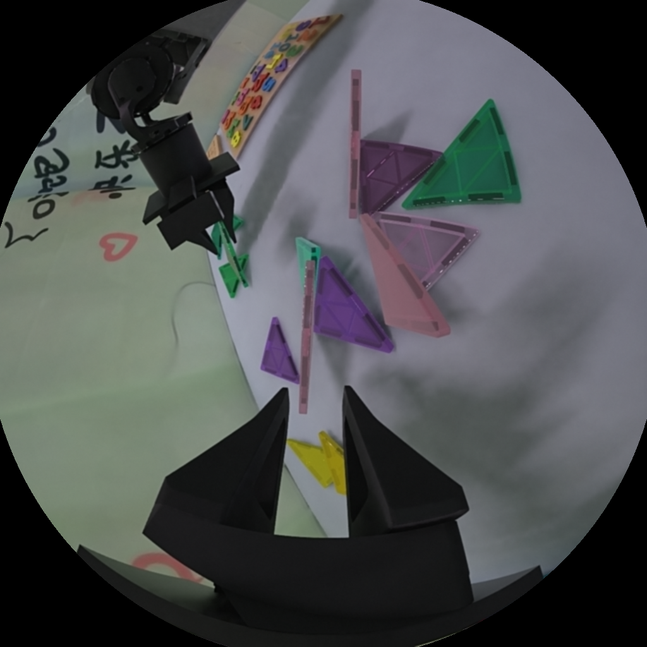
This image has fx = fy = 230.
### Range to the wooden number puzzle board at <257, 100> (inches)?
9 in

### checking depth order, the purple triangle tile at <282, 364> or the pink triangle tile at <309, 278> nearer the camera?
the pink triangle tile

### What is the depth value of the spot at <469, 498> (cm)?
10 cm

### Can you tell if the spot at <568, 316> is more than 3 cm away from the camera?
yes

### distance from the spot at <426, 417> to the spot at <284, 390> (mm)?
91 mm

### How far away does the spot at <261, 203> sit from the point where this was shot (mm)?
240 mm

